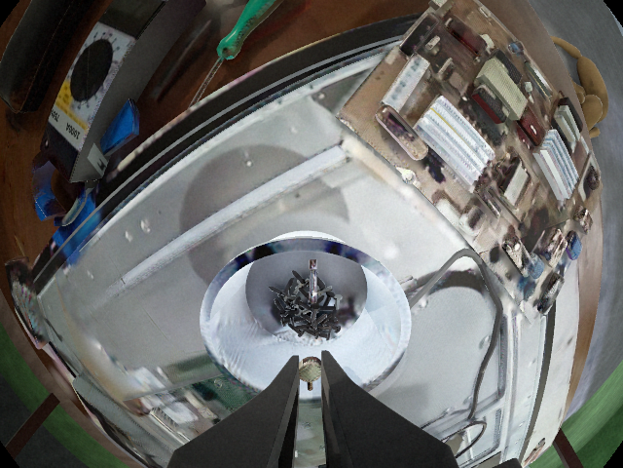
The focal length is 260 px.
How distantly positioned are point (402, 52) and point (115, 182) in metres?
0.208

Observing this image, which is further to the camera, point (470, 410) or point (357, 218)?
point (470, 410)

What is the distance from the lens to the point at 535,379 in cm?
19.9

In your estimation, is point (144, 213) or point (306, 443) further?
point (306, 443)

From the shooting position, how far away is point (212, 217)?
0.146 m

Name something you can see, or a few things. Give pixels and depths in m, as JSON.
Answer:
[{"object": "dark screws", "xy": [297, 300], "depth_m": 0.150}, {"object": "circuit board", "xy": [470, 104], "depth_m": 0.128}, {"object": "green screwdriver", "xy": [245, 26], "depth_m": 0.128}, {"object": "dark cable", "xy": [490, 287], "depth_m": 0.157}]

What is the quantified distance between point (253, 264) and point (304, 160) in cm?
6.9

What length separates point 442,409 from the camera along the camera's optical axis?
198 millimetres

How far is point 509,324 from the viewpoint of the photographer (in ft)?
0.567

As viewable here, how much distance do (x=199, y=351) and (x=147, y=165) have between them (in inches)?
5.63

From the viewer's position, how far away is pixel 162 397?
0.609ft

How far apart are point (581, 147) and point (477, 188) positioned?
14.9 centimetres

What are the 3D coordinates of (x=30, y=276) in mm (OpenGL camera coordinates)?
(-314, -47, -160)

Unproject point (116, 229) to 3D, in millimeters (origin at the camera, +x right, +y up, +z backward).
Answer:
(-142, 3, -150)

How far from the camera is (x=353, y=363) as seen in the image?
138 millimetres

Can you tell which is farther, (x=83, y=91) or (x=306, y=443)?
(x=306, y=443)

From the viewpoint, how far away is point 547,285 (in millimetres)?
161

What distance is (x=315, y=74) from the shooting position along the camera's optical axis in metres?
0.126
